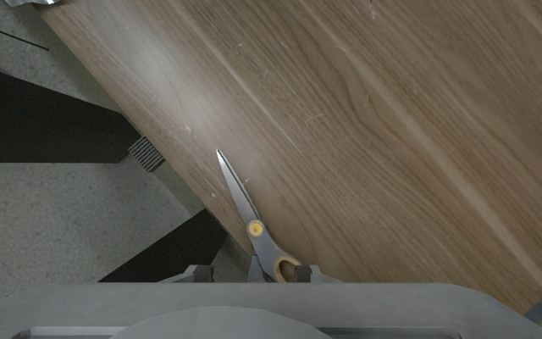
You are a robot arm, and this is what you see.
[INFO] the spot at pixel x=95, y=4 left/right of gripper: left
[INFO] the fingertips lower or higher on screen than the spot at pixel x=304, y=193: lower
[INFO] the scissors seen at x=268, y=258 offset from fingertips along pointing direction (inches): 4.9
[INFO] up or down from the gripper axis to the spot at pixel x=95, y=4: up
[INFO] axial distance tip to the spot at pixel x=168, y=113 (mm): 138
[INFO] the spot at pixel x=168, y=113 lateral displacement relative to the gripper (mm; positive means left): 99
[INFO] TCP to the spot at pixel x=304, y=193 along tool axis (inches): 5.4
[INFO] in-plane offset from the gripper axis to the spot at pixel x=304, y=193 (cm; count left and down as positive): (-4.7, -3.5)
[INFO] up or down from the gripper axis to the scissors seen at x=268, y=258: down
